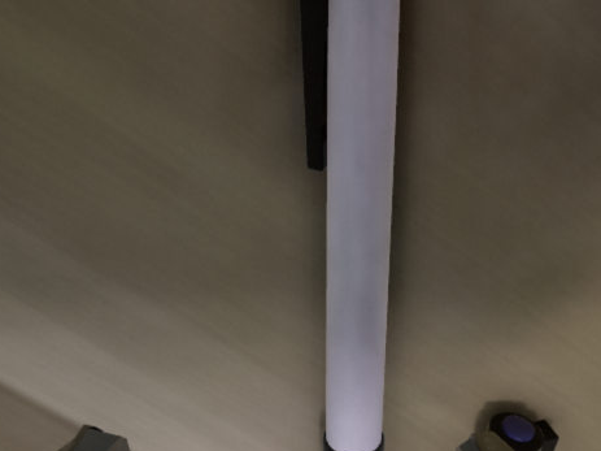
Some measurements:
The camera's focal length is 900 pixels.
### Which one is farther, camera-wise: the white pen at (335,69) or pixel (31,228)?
pixel (31,228)

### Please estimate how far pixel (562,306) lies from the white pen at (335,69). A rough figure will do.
6 centimeters

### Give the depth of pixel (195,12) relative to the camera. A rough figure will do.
13 centimeters

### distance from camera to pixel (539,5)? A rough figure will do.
12 centimeters

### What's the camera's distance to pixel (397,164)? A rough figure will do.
14 centimeters

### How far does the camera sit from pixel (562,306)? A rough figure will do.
15 centimeters

